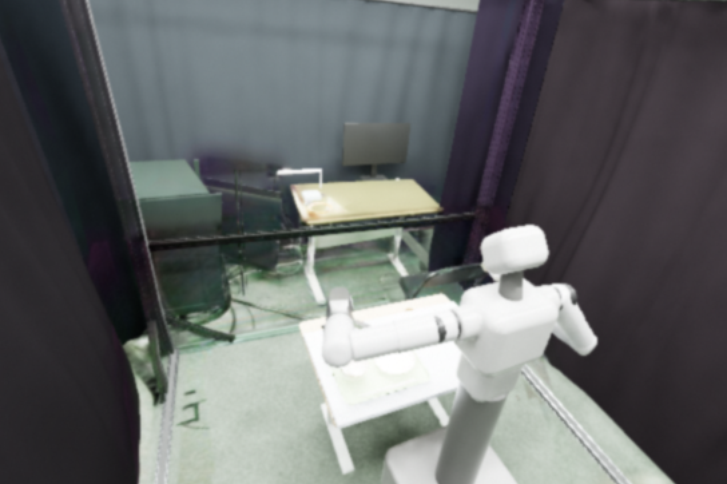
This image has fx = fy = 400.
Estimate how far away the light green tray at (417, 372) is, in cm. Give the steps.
True size ~ 38.0 cm
Edge pixels: (337, 385), (427, 370)
Apparent size = sqrt((427 - 337)**2 + (385 - 370)**2) = 91 px
Depth = focal length * true size / apparent size = 400 * 38.0 / 91 = 167.0 cm
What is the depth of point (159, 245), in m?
2.085
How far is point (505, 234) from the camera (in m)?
1.086
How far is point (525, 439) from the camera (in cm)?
218.8
